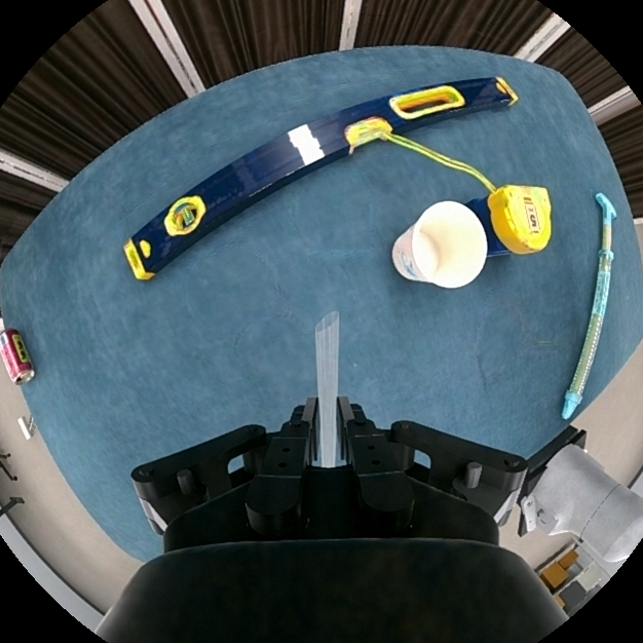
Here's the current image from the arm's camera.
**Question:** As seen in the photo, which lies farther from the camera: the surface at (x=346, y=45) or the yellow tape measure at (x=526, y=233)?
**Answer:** The surface at (x=346, y=45)

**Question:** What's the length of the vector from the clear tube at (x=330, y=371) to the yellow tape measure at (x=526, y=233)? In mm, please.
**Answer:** 215 millimetres

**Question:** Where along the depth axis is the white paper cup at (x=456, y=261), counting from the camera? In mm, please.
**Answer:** 228 millimetres

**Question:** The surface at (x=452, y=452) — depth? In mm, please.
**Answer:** 75 millimetres

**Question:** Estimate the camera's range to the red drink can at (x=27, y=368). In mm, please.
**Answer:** 237 millimetres

